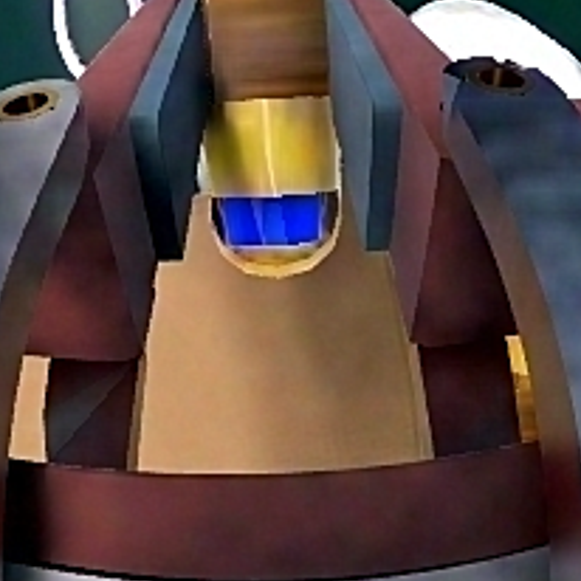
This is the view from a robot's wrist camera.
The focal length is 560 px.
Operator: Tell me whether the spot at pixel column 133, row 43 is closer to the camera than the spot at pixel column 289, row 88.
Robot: Yep.
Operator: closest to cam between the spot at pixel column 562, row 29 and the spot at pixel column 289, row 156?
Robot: Pretty sure it's the spot at pixel column 289, row 156.
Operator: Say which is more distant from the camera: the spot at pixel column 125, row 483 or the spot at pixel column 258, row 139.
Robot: It would be the spot at pixel column 258, row 139.
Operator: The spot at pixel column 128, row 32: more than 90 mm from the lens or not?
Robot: Nope.
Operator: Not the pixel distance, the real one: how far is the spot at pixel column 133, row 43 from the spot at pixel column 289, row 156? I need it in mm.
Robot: 32 mm
